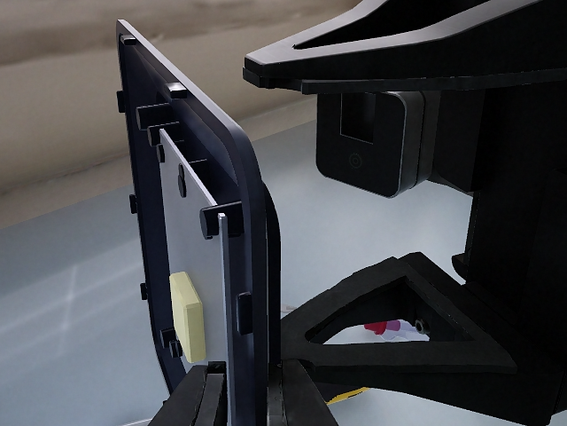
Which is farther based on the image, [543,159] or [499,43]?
[543,159]

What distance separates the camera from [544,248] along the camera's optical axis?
16.1cm

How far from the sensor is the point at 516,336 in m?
0.173

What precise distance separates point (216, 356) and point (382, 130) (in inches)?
4.97

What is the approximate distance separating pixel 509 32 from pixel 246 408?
93 millimetres

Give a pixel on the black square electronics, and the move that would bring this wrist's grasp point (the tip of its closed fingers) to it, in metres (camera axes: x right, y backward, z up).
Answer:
[221, 312], offset (-0.005, -0.012, 0.011)

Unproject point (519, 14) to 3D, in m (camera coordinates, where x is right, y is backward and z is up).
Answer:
(0.046, -0.117, 0.039)

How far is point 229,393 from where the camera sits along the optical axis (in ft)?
0.374

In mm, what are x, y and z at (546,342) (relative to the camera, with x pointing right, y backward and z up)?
(73, -167, -36)

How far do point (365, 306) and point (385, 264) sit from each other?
0.020 meters

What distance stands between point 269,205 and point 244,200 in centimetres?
1.9

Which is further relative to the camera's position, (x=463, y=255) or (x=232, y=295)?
(x=463, y=255)

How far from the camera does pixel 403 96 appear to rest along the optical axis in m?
0.210

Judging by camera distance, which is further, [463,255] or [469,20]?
[463,255]

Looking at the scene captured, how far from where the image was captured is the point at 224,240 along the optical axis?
9.9 cm

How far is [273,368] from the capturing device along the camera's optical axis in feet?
0.288

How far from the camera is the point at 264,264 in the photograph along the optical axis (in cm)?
7.4

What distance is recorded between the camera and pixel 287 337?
165 mm
